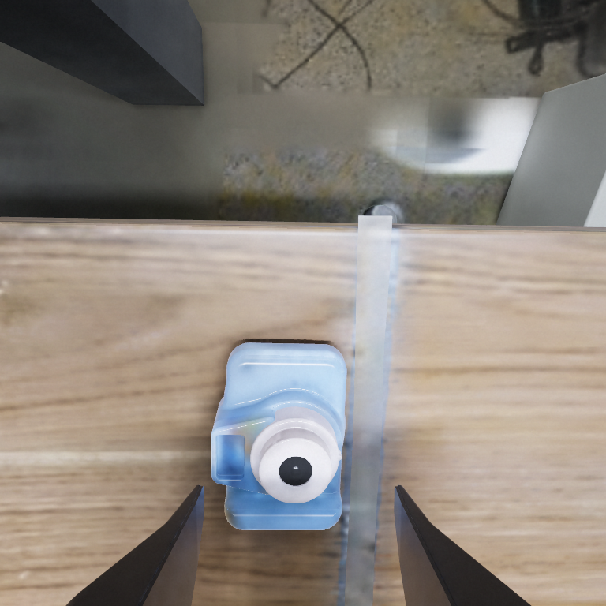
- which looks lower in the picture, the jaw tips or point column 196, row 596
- Point column 196, row 596
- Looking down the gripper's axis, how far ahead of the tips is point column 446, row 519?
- 6.1cm
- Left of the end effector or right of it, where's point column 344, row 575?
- Right
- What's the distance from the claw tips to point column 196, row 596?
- 11.7cm
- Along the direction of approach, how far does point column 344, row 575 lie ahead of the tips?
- 6.2cm
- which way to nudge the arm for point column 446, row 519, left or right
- Right
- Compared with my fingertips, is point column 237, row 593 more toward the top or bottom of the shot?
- Bottom
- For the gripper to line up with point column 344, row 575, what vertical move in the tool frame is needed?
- Down by 7.5cm
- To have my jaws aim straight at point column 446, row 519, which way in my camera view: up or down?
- Down
